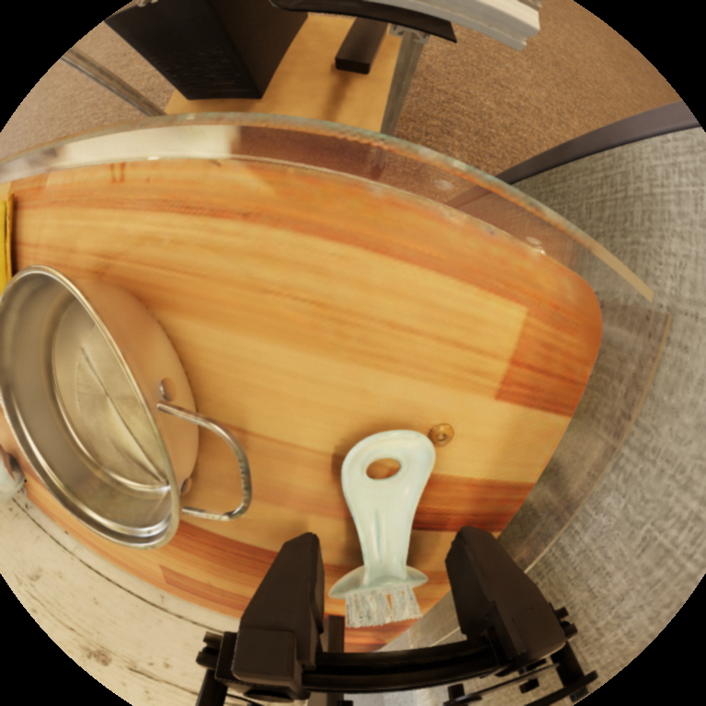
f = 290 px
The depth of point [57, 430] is 74mm.
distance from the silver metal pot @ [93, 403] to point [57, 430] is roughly 32mm
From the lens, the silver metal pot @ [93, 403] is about 78mm away.
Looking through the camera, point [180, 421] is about 66mm away.
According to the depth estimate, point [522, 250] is 69mm from the camera.
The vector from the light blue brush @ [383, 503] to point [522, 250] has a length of 89mm.
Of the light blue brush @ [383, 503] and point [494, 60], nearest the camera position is the light blue brush @ [383, 503].
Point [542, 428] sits 84mm from the camera.
